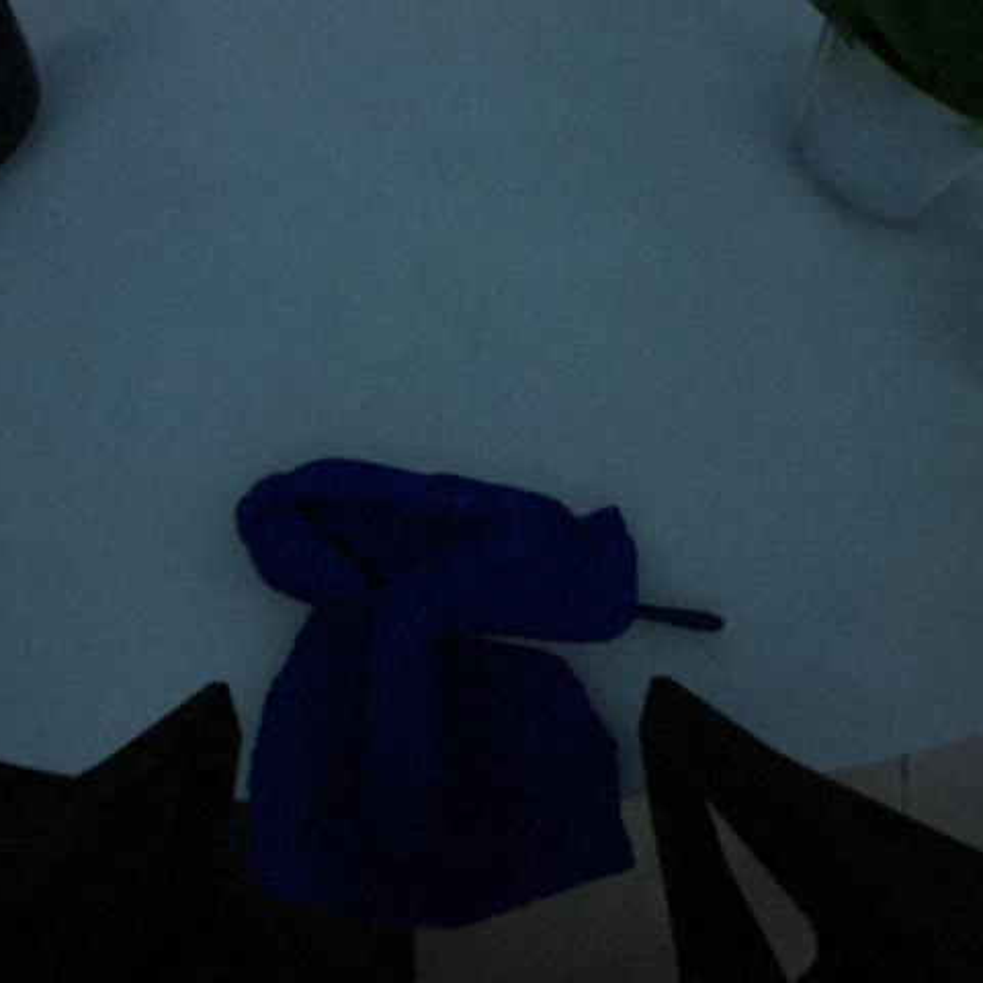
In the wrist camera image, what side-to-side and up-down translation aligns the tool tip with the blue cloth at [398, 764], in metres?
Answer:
0.009 metres to the left / 0.036 metres down
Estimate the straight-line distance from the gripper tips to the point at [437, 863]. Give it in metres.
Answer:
0.072 metres
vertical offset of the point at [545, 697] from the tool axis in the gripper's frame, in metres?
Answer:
0.048 metres down
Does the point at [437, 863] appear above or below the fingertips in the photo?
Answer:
below
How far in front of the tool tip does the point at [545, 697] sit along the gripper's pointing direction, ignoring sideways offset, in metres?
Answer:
0.052 metres
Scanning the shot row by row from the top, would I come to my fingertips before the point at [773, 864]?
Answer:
yes
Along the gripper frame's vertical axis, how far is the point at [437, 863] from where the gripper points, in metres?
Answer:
0.071 metres down
